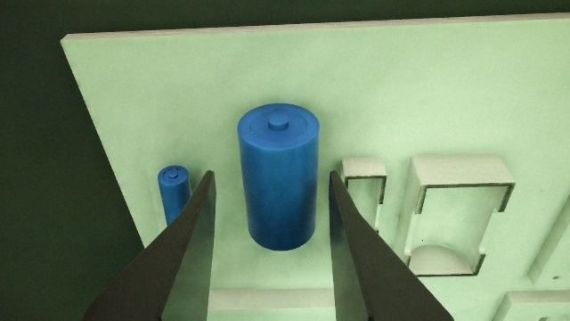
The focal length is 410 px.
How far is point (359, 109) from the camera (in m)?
0.174
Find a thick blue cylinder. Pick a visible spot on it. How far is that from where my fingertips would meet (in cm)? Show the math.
Where the fingertips would meet: pixel (272, 182), depth ≈ 16.8 cm
Thick blue cylinder: pixel (269, 197), depth ≈ 16.2 cm
Forward = object depth − fingertip depth = 16.2 − 16.8 = -0.6 cm
Right of the fingertips ≈ -0.1 cm
Down from the fingertips ≈ 0.6 cm
Straight-line distance = √(forward² + right² + down²) = √((-0.6)² + (-0.1)² + 0.6²) = 0.9 cm
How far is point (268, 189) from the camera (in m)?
0.160
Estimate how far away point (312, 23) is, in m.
0.156
